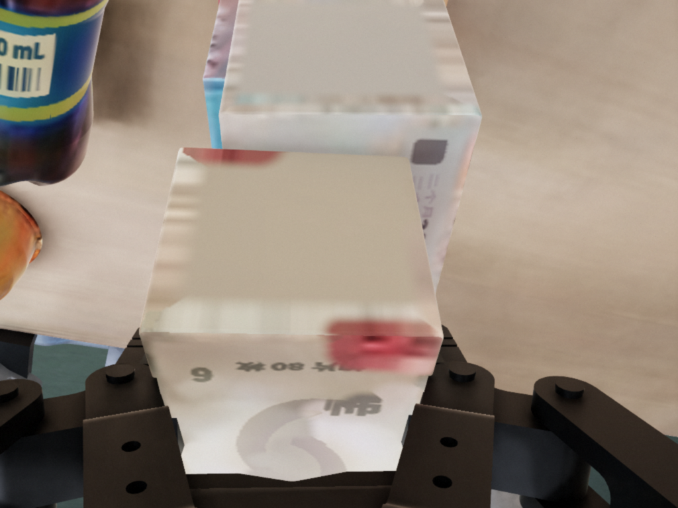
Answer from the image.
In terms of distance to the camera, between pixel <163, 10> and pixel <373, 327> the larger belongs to pixel <163, 10>.
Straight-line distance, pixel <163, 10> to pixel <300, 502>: 0.251m.
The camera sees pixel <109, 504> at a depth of 0.072m.
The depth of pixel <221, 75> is 0.194m.
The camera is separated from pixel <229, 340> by 0.104m.
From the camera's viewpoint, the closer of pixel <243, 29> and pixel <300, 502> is pixel <300, 502>.
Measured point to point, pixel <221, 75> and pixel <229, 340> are 0.115m apart.
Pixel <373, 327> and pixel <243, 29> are 0.094m apart.
